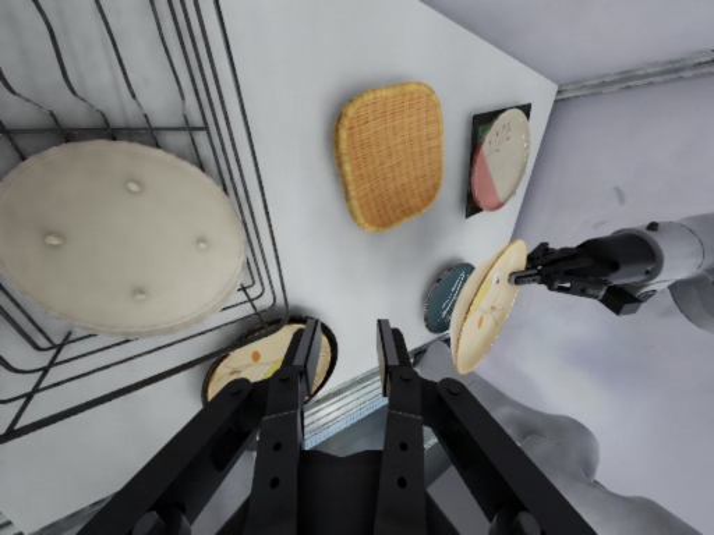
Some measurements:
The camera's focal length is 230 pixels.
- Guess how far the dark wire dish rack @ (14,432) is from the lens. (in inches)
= 7.0
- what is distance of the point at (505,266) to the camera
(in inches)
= 13.8
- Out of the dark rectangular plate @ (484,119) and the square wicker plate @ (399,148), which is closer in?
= square wicker plate
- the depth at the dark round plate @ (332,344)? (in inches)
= 17.8
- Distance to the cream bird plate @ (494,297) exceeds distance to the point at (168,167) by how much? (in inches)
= 6.1
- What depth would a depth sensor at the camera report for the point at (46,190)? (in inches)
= 7.2
